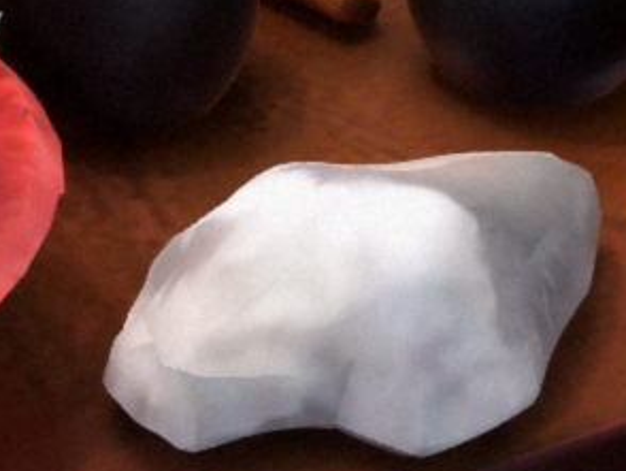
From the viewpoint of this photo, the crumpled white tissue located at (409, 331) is 266 mm away.
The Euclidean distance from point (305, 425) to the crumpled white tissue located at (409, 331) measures 26 mm.
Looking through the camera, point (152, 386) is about 271 mm away.
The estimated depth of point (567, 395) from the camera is 295 mm.
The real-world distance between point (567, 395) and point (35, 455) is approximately 99 mm.
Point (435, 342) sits 265 mm from the camera.
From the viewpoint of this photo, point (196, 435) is 269 mm away.
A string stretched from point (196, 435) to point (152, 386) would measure 12 mm.
